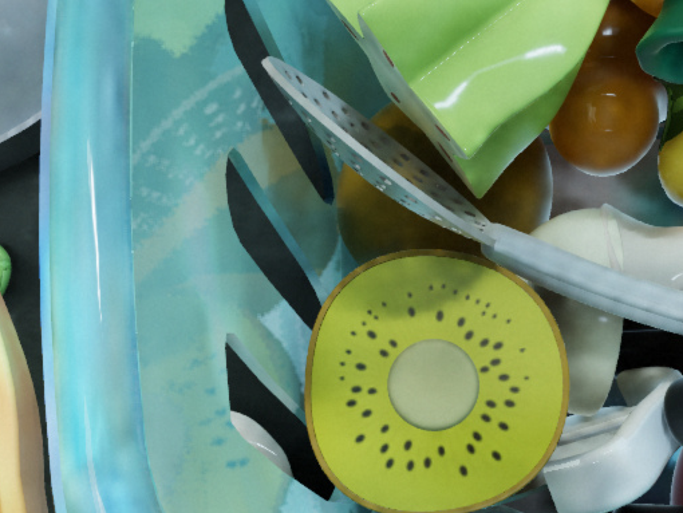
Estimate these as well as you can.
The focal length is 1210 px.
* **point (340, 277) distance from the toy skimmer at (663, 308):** 2.9 inches
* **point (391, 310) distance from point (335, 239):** 2.0 inches
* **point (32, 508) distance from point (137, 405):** 0.6 inches
